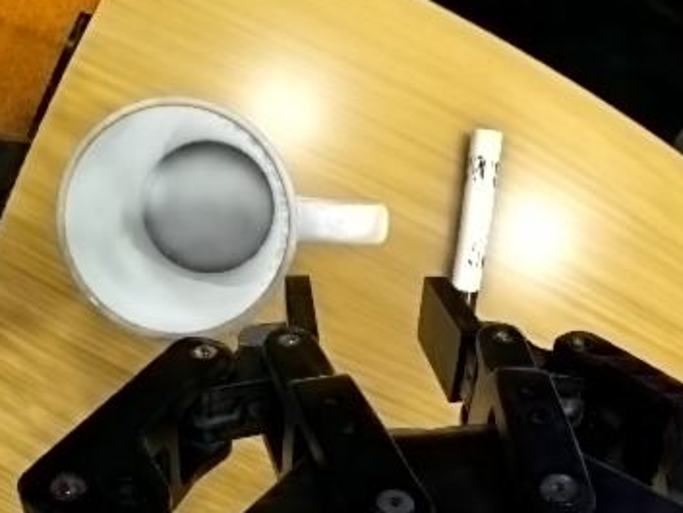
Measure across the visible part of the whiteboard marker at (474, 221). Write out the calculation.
True size ≈ 9.1 cm
Opposite edges: (466, 289), (487, 129)
Apparent size = √((487 - 466)² + (289 - 129)²) = 161 px
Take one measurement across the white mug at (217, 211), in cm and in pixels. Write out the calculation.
True size ≈ 8.6 cm
Opposite edges: (140, 336), (264, 137)
Apparent size = √((264 - 140)² + (336 - 137)²) = 234 px
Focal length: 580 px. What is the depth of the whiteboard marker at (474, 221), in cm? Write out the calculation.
Depth = focal length × true size / apparent size = 580 × 9.1 / 161 = 32.8 cm
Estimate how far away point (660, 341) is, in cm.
33.2
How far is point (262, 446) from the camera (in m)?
0.33
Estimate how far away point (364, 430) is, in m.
0.09
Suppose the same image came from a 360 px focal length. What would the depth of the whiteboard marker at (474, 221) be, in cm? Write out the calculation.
Depth = focal length × true size / apparent size = 360 × 9.1 / 161 = 20.3 cm
